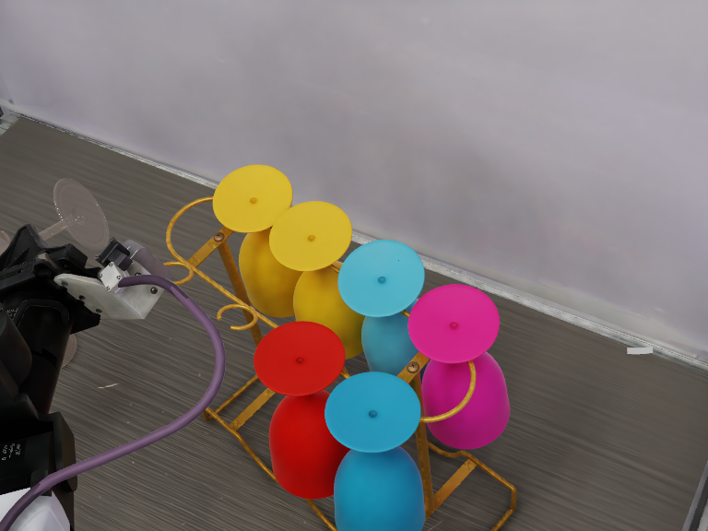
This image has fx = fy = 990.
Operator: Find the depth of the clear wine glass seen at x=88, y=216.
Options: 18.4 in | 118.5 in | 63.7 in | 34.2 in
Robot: 34.2 in
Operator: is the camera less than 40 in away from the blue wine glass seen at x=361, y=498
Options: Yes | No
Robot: Yes
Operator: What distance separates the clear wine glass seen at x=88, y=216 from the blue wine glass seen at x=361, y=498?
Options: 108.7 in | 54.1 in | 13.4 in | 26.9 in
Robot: 13.4 in
